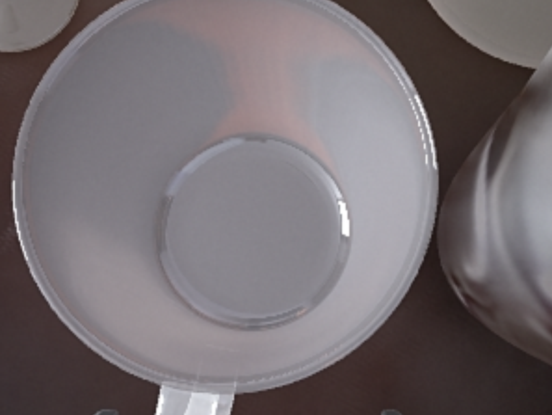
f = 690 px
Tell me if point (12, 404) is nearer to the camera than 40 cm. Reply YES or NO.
YES.

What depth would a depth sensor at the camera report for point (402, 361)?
Approximately 20.1 cm.

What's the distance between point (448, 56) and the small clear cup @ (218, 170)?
Approximately 8.0 cm.

